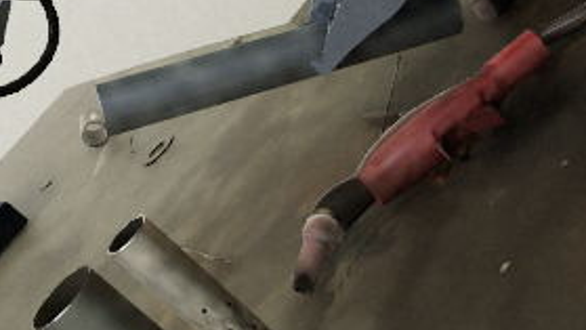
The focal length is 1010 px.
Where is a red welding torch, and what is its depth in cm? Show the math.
Pixel: (419, 141)
Endpoints: (298, 257), (543, 40)
Size in the image = sqrt((543 - 298)^2 + (257 - 40)^2) = 327 px
Actual size: about 19.9 cm
Depth = focal length * actual size / size in the image = 1010 * 19.9 / 327 = 61.5 cm
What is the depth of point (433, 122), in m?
0.619
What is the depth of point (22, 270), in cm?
114.3
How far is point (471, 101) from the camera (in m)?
0.618
